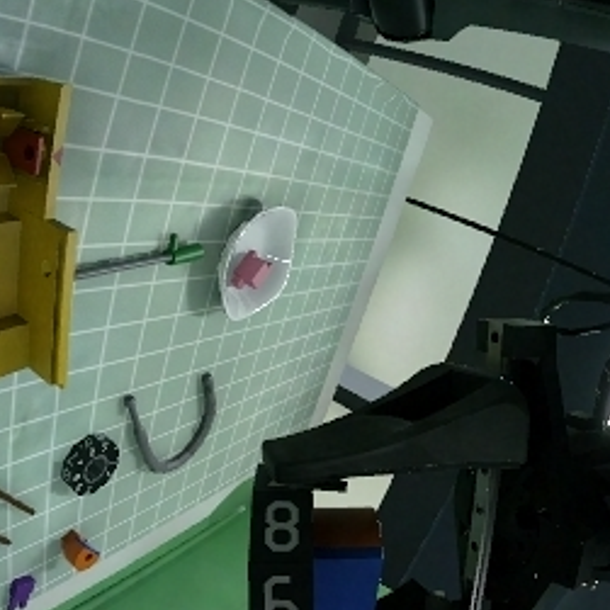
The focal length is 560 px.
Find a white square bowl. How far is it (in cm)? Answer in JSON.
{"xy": [273, 241], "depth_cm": 64.1}
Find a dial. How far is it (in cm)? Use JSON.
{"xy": [283, 545], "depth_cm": 13.1}
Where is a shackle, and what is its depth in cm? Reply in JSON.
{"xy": [207, 392], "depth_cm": 66.5}
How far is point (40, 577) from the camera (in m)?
0.530
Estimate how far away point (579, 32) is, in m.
0.349
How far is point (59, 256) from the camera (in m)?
0.318
